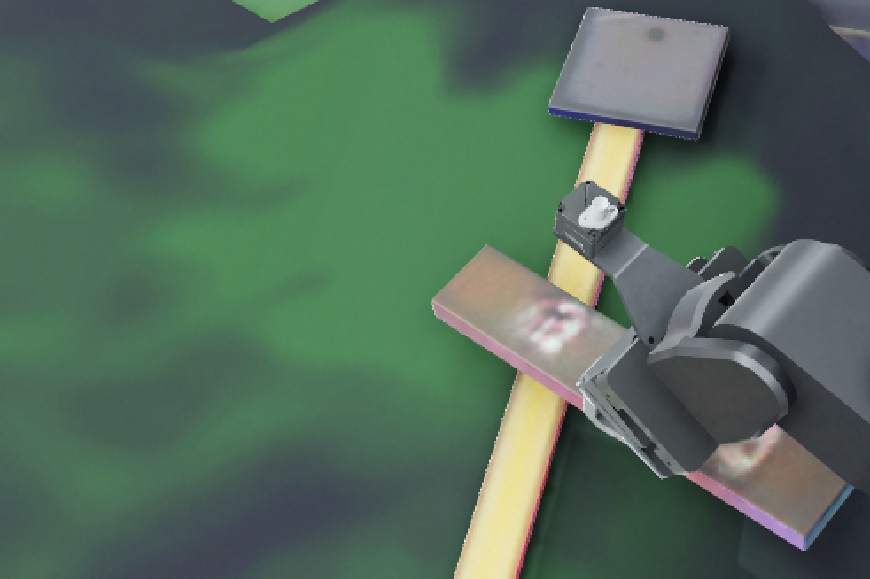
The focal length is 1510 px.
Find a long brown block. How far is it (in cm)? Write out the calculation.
Location: (498, 296)
Edge pixels: (505, 359), (551, 283)
Span in pixels = √((551 − 505)² + (359 − 283)²) = 89 px
Real span ≈ 5.3 cm
Distance = focal length × real span ÷ span in pixels = 1510 × 5.3 ÷ 89 = 89.9 cm
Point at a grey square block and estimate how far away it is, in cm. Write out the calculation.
Location: (629, 84)
Edge pixels: (567, 58), (715, 84)
Span in pixels = √((715 − 567)² + (84 − 58)²) = 150 px
Real span ≈ 10.1 cm
Distance = focal length × real span ÷ span in pixels = 1510 × 10.1 ÷ 150 = 101.7 cm
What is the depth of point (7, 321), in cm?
92.2
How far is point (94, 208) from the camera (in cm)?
97.1
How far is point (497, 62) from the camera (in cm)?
102.8
